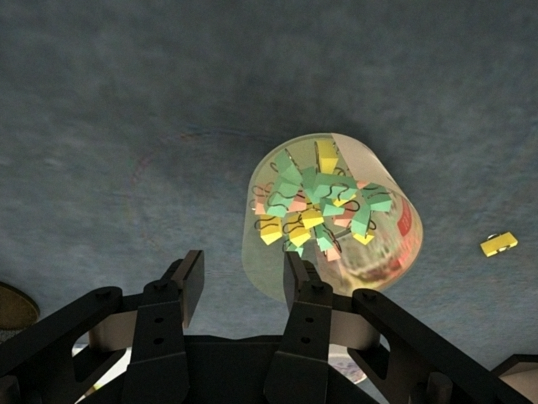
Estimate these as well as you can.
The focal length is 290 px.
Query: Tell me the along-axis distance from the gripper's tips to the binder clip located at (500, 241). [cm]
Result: 5.9 cm
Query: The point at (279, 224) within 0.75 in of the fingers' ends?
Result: no
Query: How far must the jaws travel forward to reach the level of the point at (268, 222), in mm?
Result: 41 mm
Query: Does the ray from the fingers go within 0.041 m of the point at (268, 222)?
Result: yes
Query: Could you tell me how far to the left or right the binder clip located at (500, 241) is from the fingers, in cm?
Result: 19.4 cm to the right
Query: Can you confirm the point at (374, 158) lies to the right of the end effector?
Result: yes
